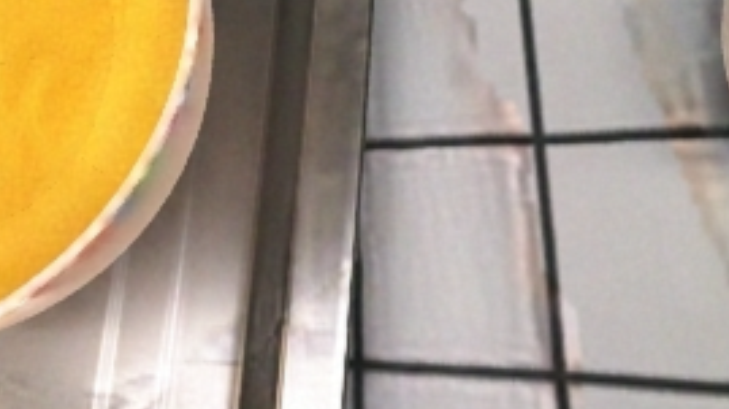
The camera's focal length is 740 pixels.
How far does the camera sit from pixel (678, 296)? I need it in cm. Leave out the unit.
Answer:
16.1
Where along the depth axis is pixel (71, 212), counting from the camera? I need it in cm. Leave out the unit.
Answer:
12.7
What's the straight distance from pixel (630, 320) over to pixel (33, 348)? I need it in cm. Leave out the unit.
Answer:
12.6
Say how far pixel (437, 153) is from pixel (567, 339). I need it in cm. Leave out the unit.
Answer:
4.4
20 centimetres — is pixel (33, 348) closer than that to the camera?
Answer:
Yes.
